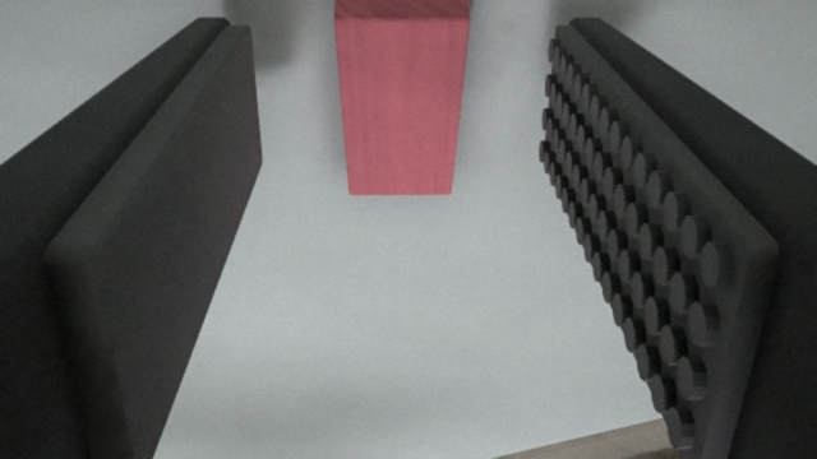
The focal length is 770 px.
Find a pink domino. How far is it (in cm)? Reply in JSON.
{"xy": [391, 117], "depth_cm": 12.3}
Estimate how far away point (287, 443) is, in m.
0.29
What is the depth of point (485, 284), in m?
0.19
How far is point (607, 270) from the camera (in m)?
0.08
